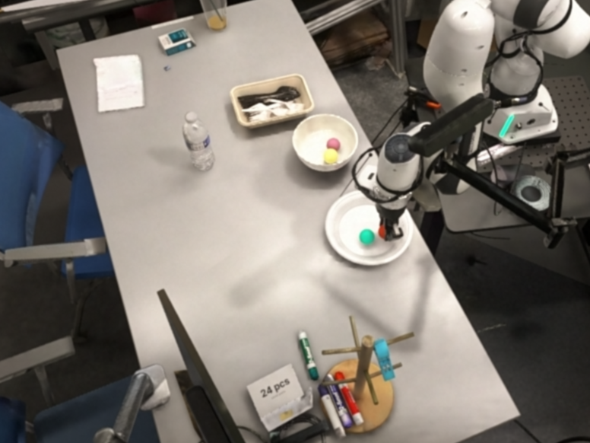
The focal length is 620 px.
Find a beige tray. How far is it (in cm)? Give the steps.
Pixel: (236, 91)
Edges: (235, 109), (309, 92)
Size in pixels = sqrt((309 - 235)^2 + (109 - 92)^2) = 76 px
Real size: about 22.2 cm
Distance = focal length * real size / size in pixels = 620 * 22.2 / 76 = 181.1 cm
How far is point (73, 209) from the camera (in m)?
2.008
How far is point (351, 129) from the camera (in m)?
1.724
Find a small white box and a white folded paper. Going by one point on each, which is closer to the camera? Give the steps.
Small white box: pixel (271, 403), depth: about 137.4 cm
White folded paper: pixel (118, 86), depth: about 187.3 cm
Depths: 137.4 < 187.3
Closer to the camera: small white box
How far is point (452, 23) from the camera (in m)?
1.074
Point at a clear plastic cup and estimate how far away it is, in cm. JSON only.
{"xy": [217, 9], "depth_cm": 192.4}
